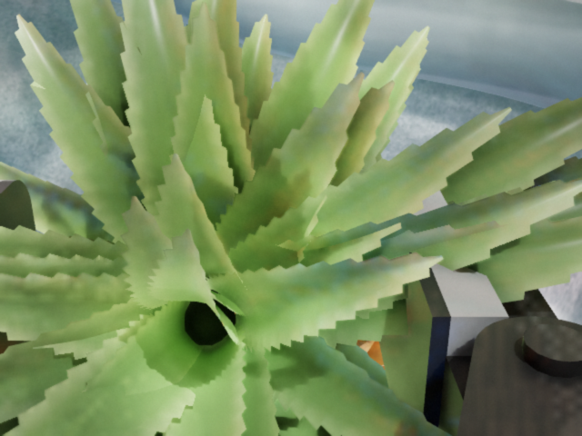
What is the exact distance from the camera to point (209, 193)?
10.1cm

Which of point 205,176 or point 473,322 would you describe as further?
point 205,176

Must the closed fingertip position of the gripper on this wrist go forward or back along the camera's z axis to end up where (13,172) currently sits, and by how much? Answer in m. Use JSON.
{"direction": "forward", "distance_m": 0.027}

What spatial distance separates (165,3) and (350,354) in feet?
0.20

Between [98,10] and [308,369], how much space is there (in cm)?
5.0

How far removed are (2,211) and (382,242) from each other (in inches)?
1.88

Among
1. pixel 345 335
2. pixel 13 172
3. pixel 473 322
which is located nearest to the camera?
pixel 473 322

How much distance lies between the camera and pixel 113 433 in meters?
0.06

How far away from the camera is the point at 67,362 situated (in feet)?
0.23

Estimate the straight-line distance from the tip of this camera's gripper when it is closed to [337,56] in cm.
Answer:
4.1

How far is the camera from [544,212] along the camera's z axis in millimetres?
62

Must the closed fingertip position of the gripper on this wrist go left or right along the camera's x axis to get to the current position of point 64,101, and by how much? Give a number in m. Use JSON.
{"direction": "left", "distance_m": 0.018}

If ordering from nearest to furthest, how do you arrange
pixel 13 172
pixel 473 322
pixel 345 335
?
pixel 473 322
pixel 345 335
pixel 13 172

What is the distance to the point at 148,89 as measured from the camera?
8.9 cm

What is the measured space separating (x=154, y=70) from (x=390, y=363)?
47 millimetres

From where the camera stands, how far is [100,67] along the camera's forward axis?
0.09 metres

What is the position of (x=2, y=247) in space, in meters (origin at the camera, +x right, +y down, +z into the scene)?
(-0.029, 0.003, 0.071)

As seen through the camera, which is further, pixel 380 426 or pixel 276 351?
pixel 276 351

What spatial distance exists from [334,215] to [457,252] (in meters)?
0.01

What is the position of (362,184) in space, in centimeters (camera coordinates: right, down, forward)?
(0.7, -0.3, 7.0)

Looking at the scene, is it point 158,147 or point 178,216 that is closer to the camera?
point 178,216

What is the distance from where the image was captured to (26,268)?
67mm

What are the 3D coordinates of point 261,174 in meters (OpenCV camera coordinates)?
(-0.003, -0.005, 0.077)

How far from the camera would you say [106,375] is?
0.07 m

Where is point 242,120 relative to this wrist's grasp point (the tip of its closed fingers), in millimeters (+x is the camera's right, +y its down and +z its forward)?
(4, -21, 17)

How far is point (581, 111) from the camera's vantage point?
89 millimetres
